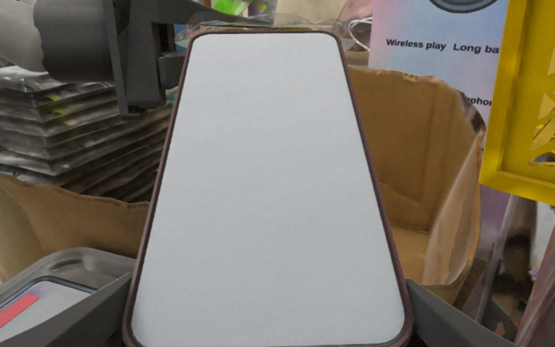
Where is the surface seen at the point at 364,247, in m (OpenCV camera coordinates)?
(0.025, 0.021, 0.111)

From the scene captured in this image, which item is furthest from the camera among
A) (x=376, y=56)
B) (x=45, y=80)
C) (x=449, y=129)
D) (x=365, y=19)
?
(x=365, y=19)

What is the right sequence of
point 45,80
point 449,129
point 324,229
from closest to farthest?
point 324,229 → point 45,80 → point 449,129

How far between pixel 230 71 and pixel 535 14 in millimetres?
139

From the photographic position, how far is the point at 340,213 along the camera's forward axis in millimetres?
119

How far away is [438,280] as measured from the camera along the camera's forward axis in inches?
13.62

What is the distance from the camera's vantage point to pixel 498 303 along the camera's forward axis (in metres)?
0.688

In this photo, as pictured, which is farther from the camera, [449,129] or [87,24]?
[449,129]

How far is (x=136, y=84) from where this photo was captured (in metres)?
0.247

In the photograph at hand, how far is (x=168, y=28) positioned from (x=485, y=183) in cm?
23.4

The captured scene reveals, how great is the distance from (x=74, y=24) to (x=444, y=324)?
0.254m

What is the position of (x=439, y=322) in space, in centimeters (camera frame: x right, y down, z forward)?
(3.5, 3.3, 8.5)

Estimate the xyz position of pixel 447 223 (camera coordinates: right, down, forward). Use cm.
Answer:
(17.1, 5.0, 38.9)

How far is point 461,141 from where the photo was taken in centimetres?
45.1

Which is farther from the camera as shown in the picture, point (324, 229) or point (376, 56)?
point (376, 56)

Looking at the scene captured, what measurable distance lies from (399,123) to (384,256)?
40.3 cm

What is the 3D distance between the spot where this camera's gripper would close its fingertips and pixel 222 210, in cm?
2.8

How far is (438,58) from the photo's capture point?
1.902ft

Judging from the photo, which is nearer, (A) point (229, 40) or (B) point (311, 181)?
(B) point (311, 181)

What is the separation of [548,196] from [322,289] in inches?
5.87

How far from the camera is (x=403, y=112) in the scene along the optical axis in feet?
1.566

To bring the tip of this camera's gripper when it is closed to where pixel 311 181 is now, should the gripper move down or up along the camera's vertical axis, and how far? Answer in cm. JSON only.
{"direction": "up", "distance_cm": 3.2}

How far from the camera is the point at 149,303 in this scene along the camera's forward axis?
10.0 cm

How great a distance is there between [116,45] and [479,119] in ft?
1.219

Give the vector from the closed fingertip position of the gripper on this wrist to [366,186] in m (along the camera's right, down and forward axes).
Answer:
(0.031, -0.031, 0.013)

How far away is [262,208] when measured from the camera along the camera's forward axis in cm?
12.0

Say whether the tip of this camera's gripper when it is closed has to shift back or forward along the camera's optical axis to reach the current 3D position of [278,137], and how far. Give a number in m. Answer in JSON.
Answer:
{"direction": "forward", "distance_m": 0.029}
